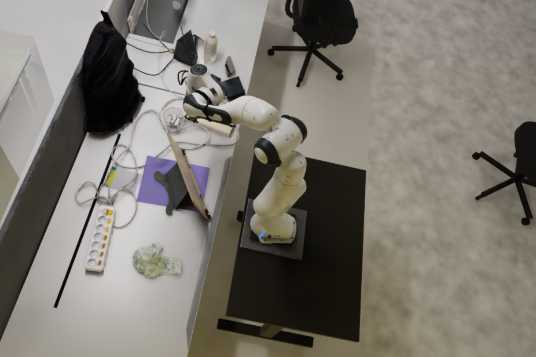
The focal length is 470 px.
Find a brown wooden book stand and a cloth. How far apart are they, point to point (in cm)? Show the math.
Brown wooden book stand: pixel (176, 186), depth ≈ 228.1 cm
Cloth: pixel (145, 260), depth ≈ 210.3 cm
Gap in the image plane ≈ 35.1 cm
Depth gap = 228.1 − 210.3 = 17.8 cm
Straight-line distance = √(gap in the image plane² + depth gap²) = √(35.1² + 17.8²) = 39.4 cm
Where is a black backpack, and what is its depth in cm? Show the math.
Pixel: (108, 57)
Opposite edges: (104, 11), (117, 129)
Span in pixels = √((117 − 104)² + (129 − 11)²) = 119 px
Physical span ≈ 57.2 cm
Depth = focal length × physical span / span in pixels = 470 × 57.2 / 119 = 225.9 cm
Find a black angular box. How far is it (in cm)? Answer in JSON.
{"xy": [191, 52], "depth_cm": 265.1}
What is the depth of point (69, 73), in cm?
258.2
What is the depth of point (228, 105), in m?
1.744
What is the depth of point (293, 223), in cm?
227.8
